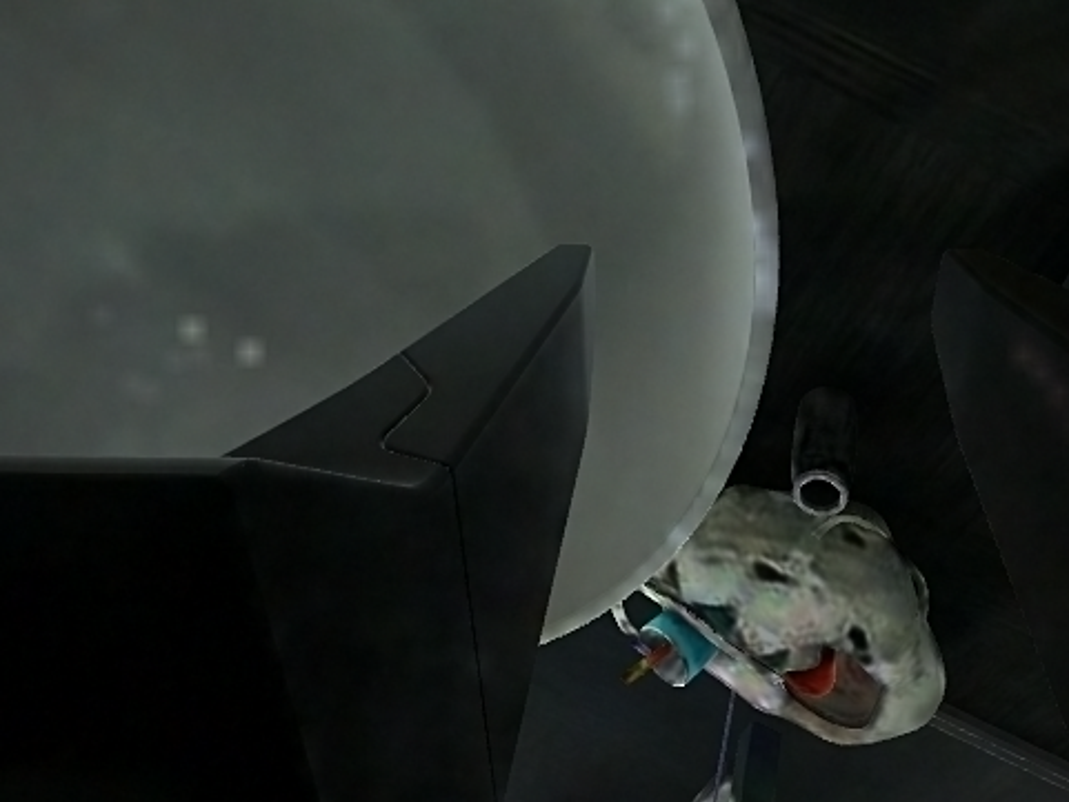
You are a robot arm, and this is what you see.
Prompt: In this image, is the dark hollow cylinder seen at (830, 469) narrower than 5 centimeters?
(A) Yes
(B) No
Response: (B)

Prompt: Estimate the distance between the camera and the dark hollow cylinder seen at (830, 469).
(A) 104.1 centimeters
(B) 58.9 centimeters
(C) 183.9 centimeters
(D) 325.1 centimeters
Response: (A)

